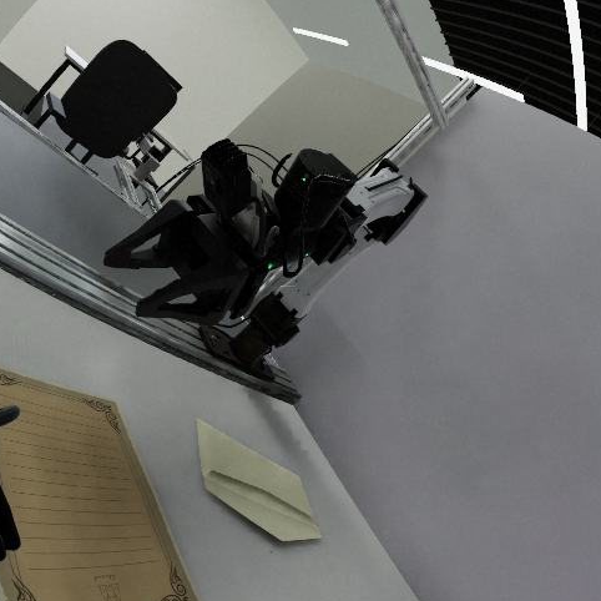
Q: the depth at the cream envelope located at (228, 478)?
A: 19.4 in.
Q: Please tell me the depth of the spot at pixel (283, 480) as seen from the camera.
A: 23.2 in.
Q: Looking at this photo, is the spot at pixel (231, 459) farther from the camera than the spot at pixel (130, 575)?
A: Yes.
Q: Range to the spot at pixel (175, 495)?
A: 15.3 in.
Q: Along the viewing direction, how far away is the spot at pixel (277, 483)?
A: 22.4 in.
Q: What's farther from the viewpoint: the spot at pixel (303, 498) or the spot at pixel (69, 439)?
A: The spot at pixel (303, 498).
